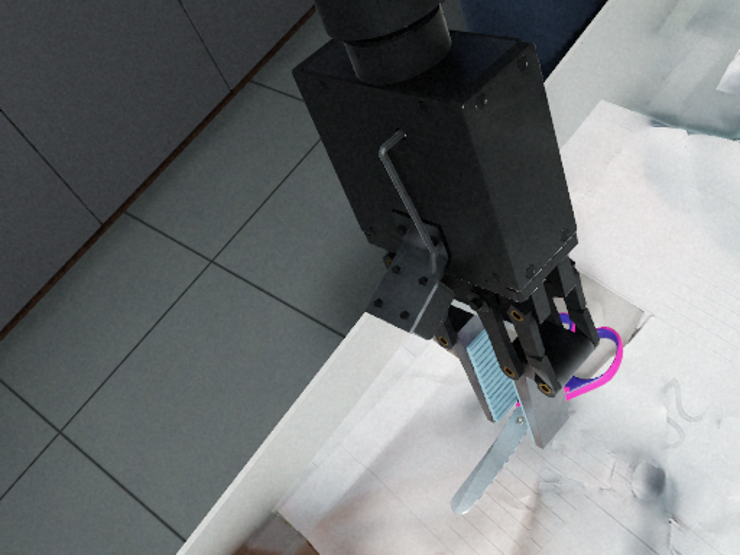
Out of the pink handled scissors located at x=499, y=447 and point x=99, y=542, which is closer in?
The pink handled scissors located at x=499, y=447
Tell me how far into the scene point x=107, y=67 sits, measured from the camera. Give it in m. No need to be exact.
Roughly 1.8 metres
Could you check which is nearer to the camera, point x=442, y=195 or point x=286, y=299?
Point x=442, y=195
